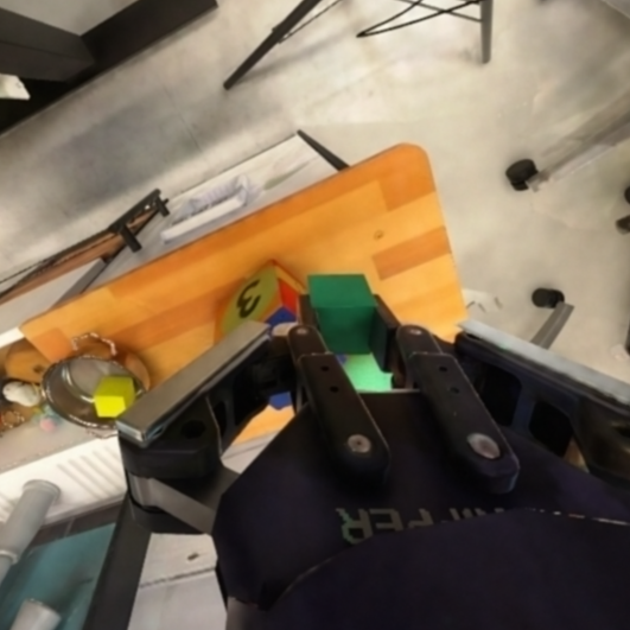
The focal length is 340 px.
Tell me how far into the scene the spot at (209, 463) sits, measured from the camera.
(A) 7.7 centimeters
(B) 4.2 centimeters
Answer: A
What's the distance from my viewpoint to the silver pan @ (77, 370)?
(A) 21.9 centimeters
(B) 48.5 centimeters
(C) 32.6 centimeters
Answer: C
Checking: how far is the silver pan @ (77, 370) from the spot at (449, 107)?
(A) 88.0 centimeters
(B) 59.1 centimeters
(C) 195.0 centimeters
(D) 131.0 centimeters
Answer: A
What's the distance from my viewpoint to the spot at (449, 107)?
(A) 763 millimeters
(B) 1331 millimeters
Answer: A
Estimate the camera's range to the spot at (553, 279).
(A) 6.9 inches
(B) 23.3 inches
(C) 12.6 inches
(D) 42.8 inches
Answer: D
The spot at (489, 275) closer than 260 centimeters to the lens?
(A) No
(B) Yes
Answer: B
